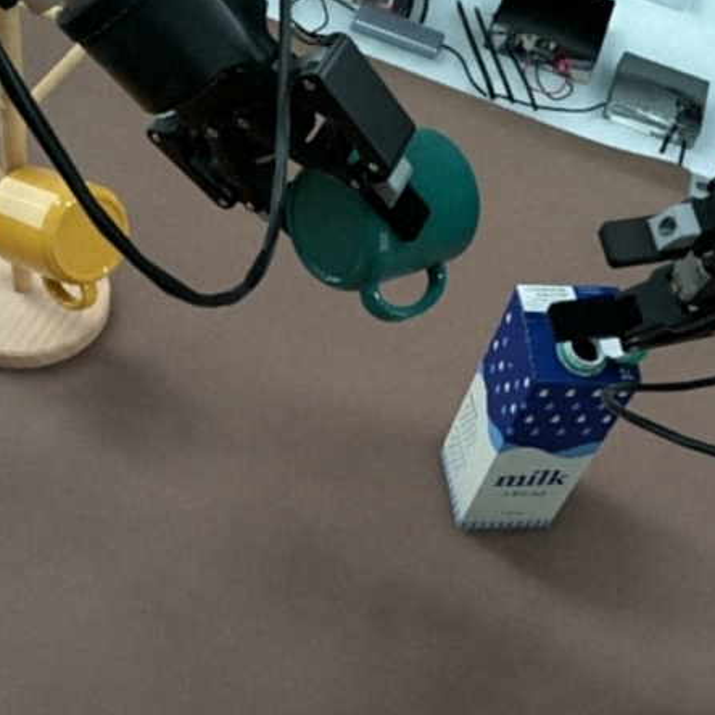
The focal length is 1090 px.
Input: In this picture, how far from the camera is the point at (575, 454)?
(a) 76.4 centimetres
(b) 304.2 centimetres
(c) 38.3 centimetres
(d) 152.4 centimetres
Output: (a) 76.4 centimetres
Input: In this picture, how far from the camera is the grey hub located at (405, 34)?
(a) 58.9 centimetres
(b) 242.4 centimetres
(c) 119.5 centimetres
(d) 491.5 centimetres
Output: (c) 119.5 centimetres
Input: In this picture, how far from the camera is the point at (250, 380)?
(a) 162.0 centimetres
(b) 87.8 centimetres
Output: (b) 87.8 centimetres
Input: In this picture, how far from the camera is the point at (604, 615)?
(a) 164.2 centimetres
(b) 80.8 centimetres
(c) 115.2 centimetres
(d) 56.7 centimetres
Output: (b) 80.8 centimetres
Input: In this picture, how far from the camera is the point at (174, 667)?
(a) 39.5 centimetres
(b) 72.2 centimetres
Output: (b) 72.2 centimetres
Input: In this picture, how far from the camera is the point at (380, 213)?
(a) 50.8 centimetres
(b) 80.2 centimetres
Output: (a) 50.8 centimetres
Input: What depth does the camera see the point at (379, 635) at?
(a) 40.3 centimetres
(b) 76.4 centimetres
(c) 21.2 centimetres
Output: (b) 76.4 centimetres
